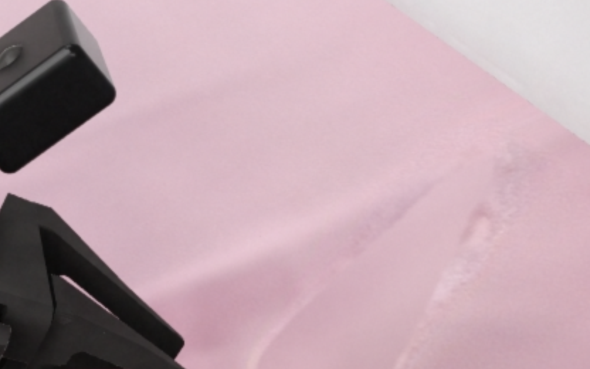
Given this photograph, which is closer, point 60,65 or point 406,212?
point 60,65

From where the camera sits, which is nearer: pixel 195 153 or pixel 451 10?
pixel 195 153

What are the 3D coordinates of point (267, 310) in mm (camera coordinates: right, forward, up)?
(-19, 662, -85)

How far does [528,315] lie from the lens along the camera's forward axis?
0.670 meters

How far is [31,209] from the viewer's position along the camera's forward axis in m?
0.341

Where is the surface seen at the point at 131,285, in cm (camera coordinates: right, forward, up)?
(-11.0, 65.2, -6.8)

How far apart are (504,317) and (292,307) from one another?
0.142m

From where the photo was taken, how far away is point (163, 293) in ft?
2.141

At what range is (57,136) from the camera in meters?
0.281

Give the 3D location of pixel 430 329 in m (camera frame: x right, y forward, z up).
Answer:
(0.090, 0.656, -0.097)

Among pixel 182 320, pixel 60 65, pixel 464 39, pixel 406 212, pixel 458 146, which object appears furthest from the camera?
pixel 464 39

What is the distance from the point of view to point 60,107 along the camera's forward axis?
27.6 cm

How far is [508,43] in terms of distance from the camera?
88.1 cm

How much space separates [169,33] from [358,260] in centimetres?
33.5

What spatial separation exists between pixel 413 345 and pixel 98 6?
49.5 centimetres

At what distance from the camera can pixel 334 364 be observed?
63.0 centimetres

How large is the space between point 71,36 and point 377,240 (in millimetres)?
466

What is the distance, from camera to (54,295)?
0.992 ft

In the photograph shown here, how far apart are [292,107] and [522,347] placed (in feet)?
0.976

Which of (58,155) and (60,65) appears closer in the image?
(60,65)

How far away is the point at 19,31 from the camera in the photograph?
295 mm

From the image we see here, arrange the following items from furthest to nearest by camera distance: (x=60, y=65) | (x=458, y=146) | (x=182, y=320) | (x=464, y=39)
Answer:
(x=464, y=39)
(x=458, y=146)
(x=182, y=320)
(x=60, y=65)

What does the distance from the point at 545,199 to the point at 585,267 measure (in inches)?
2.91
